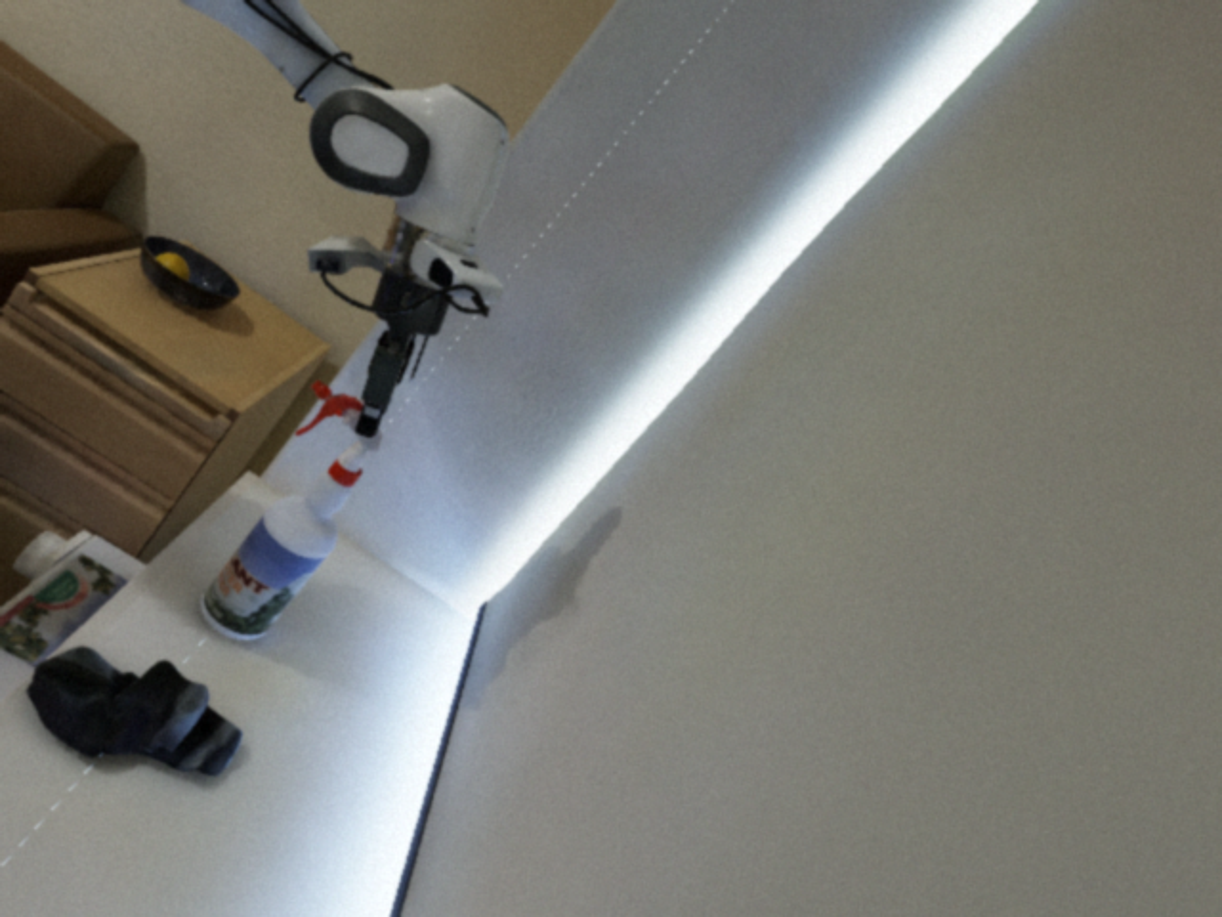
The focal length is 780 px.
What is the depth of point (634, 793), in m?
0.536
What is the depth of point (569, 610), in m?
0.906
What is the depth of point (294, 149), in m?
1.790
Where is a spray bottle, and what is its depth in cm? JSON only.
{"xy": [285, 532], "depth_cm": 86.5}
